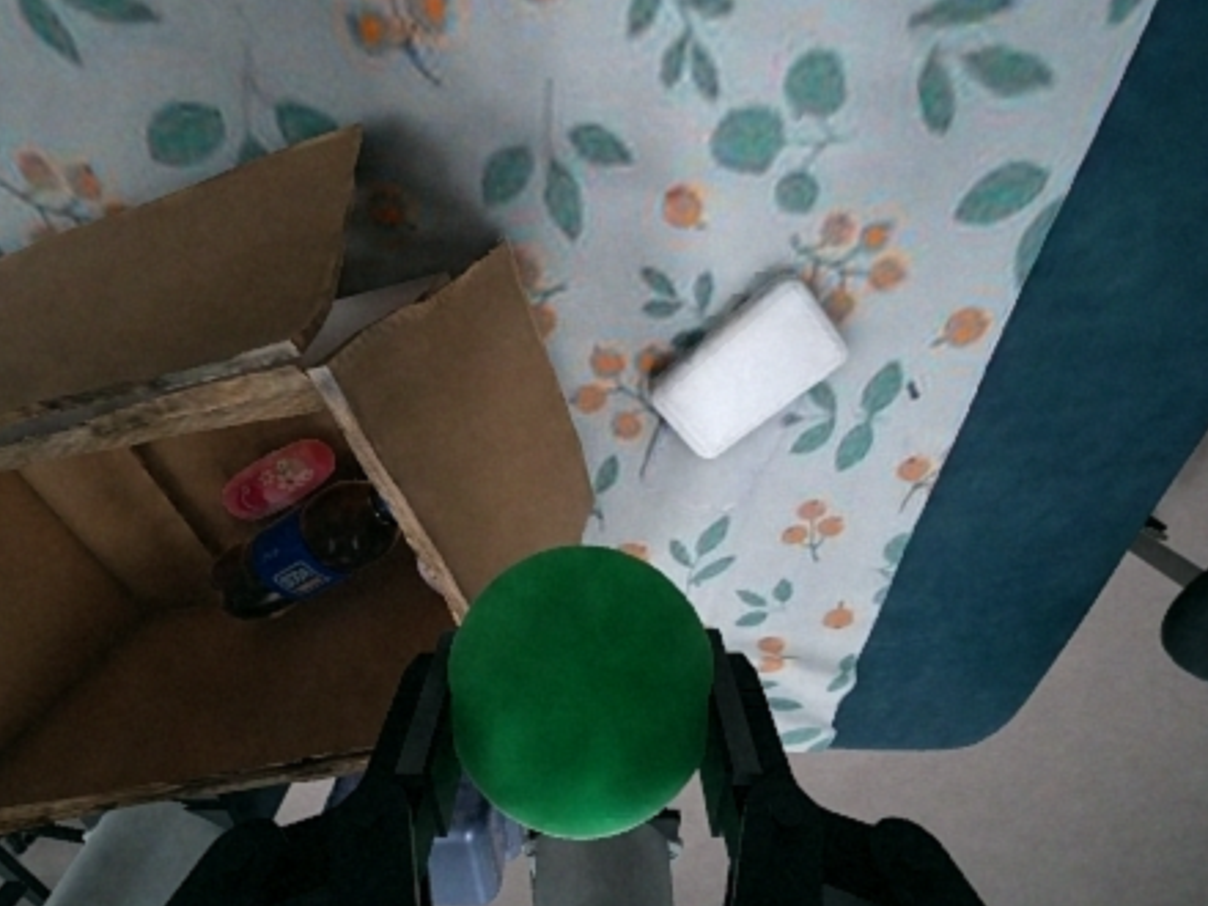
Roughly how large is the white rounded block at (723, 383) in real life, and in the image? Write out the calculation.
True size: about 10.7 cm
Edge pixels: (670, 424), (823, 310)
Size in pixels = sqrt((823 - 670)^2 + (424 - 310)^2) = 191 px
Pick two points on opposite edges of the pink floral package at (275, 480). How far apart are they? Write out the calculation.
True size: about 7.7 cm
Edge pixels: (228, 509), (329, 449)
Size in pixels = sqrt((329 - 228)^2 + (509 - 449)^2) = 117 px
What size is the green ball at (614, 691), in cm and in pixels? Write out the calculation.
True size: about 5.2 cm
Edge pixels: (450, 691), (710, 691)
Size in pixels = 710 - 450 = 260 px
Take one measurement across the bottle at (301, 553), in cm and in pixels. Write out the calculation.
True size: about 5.4 cm
Edge pixels: (280, 518), (324, 589)
Size in pixels = sqrt((324 - 280)^2 + (589 - 518)^2) = 84 px
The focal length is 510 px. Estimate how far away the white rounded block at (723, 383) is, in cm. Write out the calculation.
Depth = focal length * true size / size in pixels = 510 * 10.7 / 191 = 28.6 cm
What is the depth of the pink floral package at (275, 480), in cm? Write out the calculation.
Depth = focal length * true size / size in pixels = 510 * 7.7 / 117 = 33.6 cm
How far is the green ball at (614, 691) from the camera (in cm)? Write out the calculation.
Depth = focal length * true size / size in pixels = 510 * 5.2 / 260 = 10.2 cm
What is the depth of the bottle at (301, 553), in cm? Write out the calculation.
Depth = focal length * true size / size in pixels = 510 * 5.4 / 84 = 32.8 cm
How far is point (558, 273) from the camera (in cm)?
29.8
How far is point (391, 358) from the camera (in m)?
0.18
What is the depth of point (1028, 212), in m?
0.28
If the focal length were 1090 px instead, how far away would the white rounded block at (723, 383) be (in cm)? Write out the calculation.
Depth = focal length * true size / size in pixels = 1090 * 10.7 / 191 = 61.1 cm
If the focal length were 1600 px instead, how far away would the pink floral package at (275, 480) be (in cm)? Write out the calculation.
Depth = focal length * true size / size in pixels = 1600 * 7.7 / 117 = 105.3 cm
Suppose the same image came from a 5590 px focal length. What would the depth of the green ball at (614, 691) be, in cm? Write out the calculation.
Depth = focal length * true size / size in pixels = 5590 * 5.2 / 260 = 111.8 cm
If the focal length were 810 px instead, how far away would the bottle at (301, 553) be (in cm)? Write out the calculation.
Depth = focal length * true size / size in pixels = 810 * 5.4 / 84 = 52.1 cm
